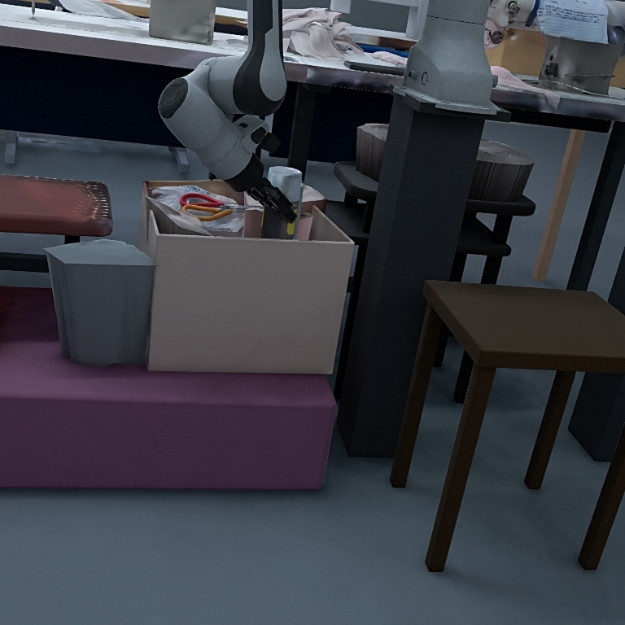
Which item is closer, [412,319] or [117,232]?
[412,319]

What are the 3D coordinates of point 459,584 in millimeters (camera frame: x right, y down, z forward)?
(262, 486, 1410)

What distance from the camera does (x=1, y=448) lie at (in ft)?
4.702

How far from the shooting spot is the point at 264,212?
1.533m

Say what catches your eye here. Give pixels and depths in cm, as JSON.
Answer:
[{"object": "blue-grey container", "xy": [94, 317], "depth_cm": 147.5}]

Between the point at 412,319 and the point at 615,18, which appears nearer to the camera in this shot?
the point at 412,319

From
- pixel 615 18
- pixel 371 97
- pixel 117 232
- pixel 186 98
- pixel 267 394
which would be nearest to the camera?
pixel 186 98

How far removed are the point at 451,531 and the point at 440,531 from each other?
0.77 inches

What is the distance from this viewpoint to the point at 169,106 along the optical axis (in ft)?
4.259

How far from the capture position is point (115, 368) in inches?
60.34

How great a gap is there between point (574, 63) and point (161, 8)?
41.72 inches

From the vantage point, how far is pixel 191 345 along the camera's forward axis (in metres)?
1.540

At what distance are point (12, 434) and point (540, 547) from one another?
1.020 meters

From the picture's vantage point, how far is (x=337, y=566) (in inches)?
55.45

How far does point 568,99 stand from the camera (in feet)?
6.344

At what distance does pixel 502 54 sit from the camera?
7.625 ft

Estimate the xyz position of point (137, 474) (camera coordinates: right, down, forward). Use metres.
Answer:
(-0.334, 0.309, 1.507)

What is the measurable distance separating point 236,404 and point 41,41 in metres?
0.886
